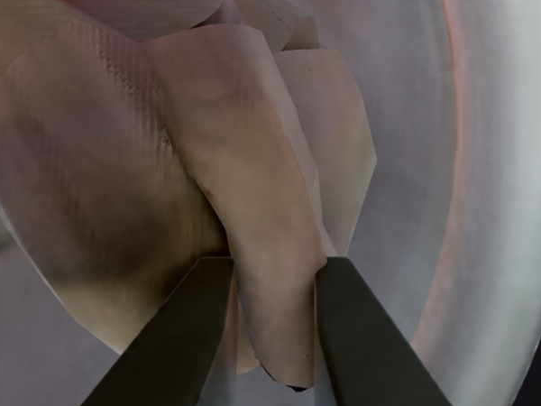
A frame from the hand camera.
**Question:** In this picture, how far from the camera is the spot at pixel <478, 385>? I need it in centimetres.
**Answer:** Approx. 14.9cm

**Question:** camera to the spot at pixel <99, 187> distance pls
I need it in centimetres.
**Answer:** Approx. 8.8cm

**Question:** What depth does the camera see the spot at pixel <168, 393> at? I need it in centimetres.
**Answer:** Approx. 7.0cm

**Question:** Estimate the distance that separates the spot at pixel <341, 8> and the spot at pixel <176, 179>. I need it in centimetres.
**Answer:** Approx. 10.6cm

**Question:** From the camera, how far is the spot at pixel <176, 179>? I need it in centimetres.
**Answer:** Approx. 9.1cm

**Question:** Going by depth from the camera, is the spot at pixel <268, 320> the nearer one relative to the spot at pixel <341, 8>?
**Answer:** Yes

